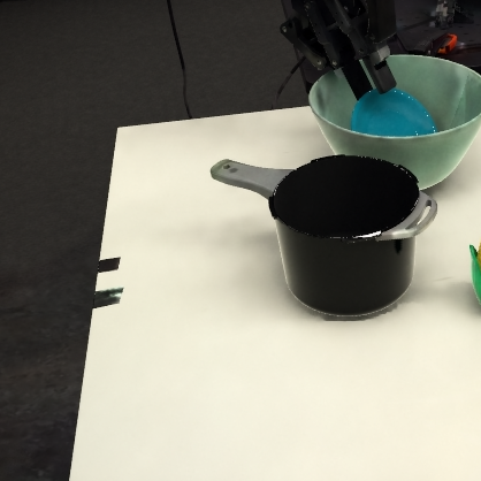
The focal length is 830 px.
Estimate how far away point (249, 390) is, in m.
0.577
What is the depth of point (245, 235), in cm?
73.1
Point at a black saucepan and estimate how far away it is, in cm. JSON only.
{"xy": [340, 220], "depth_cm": 70.2}
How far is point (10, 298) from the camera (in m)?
1.887
